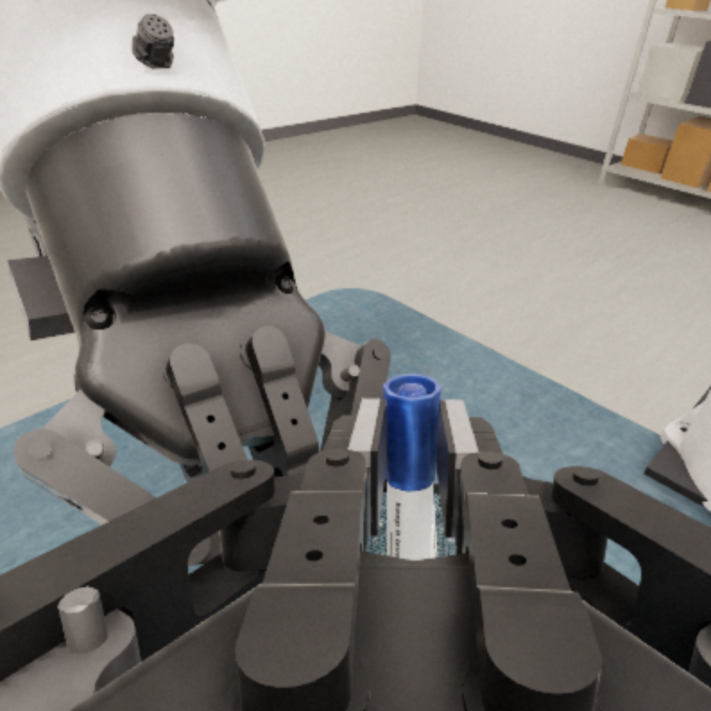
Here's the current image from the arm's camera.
From this vantage point, how far off is the blue-capped marker seen at (416, 511)? -> Around 0.162 m.
From this vantage point, how far off is the surface at (668, 681)? -> Around 0.060 m.
From this vantage point, how far off is the surface at (110, 357)? -> Around 0.172 m.
From this vantage point, how far off is the surface at (15, 158)? -> Around 0.177 m.
From this vantage point, how far off is the surface at (54, 18)? -> Around 0.168 m.
